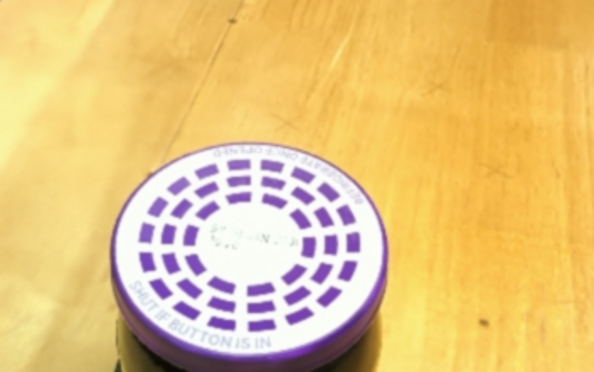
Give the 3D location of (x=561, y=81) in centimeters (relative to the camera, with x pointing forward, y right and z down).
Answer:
(44.1, 14.7, -5.8)

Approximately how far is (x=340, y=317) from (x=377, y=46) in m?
0.312

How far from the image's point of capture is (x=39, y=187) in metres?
0.374

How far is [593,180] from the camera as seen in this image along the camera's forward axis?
389mm

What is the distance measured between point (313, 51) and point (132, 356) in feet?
0.969

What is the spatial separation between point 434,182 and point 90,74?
200 millimetres

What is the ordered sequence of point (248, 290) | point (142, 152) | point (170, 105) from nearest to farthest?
point (248, 290) → point (142, 152) → point (170, 105)

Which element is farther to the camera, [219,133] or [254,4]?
[254,4]

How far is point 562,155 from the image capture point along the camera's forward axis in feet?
1.314

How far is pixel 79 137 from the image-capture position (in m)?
0.399

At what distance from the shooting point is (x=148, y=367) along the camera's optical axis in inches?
7.21

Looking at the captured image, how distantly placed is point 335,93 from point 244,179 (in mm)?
238

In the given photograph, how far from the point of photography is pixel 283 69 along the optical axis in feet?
1.448

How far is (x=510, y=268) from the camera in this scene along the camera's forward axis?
0.351m

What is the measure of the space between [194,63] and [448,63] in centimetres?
14.6

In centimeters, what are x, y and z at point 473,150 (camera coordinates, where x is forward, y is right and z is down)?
(40.1, 9.0, -1.8)

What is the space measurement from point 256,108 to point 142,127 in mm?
62

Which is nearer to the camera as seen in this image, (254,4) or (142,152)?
(142,152)

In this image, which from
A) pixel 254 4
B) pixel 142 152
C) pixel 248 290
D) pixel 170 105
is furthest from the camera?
pixel 254 4

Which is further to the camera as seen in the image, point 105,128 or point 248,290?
point 105,128

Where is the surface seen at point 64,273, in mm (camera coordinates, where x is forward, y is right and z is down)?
(340, -103, 39)

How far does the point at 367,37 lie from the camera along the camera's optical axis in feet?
1.522

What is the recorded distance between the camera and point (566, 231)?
14.43 inches
